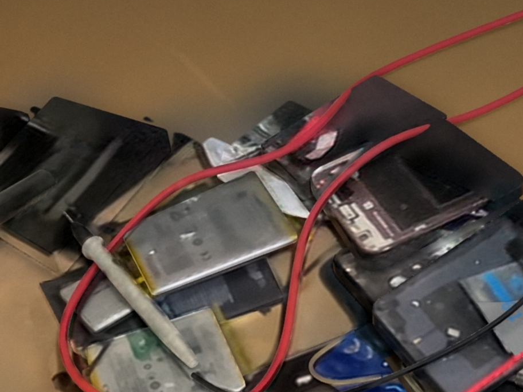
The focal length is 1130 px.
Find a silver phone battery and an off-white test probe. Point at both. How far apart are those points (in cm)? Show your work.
Silver phone battery: pixel (244, 234), depth ~ 63.6 cm
Off-white test probe: pixel (101, 258), depth ~ 62.4 cm
Offset across the image ~ 7.9 cm
Depth offset = 63.6 - 62.4 = 1.2 cm
Straight-line distance = sqrt(offset across the image**2 + depth offset**2) = sqrt(7.9**2 + 1.2**2) = 8.0 cm
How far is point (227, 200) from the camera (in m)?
0.655
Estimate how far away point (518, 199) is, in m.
0.645
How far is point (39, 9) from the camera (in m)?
0.859
